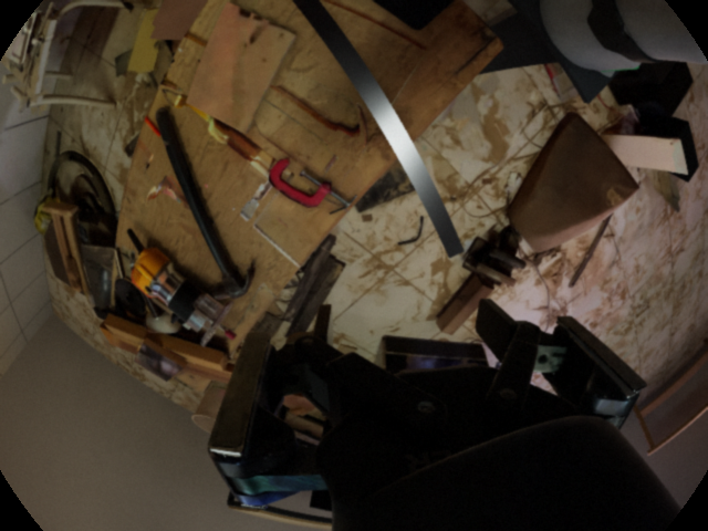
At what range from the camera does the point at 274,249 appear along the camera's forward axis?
428mm

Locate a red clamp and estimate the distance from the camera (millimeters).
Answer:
(276, 172), 350 millimeters

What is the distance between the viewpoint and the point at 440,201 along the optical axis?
36.6 centimetres

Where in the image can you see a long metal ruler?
[343, 43]

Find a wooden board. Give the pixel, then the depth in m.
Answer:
(231, 49), 0.256 m

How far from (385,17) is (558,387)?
1.256 feet

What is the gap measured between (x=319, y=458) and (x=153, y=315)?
0.615 metres

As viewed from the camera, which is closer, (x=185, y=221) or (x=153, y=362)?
(x=185, y=221)

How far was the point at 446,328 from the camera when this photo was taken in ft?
3.840

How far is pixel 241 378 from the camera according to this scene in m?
0.078

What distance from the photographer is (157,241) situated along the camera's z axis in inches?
17.06

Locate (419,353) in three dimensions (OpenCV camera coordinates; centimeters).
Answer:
(31.5, 42.1, 128.0)

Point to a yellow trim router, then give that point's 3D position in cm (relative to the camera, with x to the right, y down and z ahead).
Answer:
(148, 276), at (-34.9, 1.8, 39.1)

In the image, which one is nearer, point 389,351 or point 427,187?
point 427,187

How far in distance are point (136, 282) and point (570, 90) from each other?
1.370m

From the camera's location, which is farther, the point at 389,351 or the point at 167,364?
the point at 389,351

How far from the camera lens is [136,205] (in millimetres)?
394

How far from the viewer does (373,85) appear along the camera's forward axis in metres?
0.290

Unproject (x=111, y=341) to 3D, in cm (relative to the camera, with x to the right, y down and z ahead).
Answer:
(-70.1, 21.9, 57.9)

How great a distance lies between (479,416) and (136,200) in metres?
0.555

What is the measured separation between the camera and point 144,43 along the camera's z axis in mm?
593
